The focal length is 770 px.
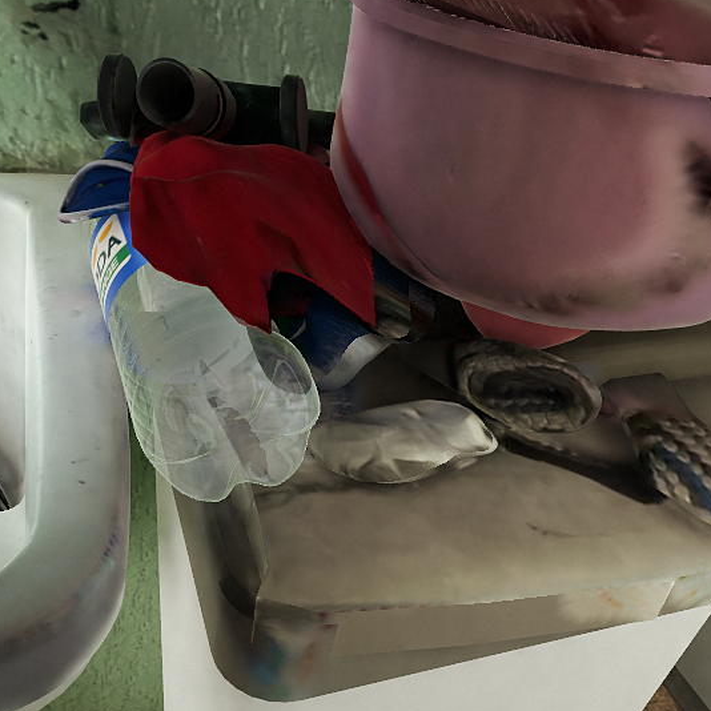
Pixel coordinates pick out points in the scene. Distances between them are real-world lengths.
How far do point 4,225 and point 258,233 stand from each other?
0.335 meters

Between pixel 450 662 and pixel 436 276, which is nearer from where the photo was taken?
pixel 436 276

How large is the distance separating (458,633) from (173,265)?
0.245 meters

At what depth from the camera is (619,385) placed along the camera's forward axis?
0.498 metres

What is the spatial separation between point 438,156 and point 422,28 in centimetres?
5.9

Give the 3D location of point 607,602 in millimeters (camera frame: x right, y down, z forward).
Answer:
(145, 142, 441)

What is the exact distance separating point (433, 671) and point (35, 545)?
0.904 ft

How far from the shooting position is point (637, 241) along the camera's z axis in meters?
0.353

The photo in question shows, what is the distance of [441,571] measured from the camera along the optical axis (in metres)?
0.401

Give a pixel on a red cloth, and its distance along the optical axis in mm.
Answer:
[297,223], 373 mm

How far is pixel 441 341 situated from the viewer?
1.523 feet

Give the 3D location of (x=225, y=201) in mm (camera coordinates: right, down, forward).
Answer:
(-60, -71, 355)

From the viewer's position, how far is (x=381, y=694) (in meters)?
0.469

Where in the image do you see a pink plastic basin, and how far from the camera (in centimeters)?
(593, 200), 33.9 centimeters

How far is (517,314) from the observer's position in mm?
408

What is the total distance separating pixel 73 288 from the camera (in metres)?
0.477

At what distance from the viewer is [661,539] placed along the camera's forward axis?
45.1 centimetres

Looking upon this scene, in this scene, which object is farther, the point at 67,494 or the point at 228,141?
the point at 228,141

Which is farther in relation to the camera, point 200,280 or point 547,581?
point 547,581
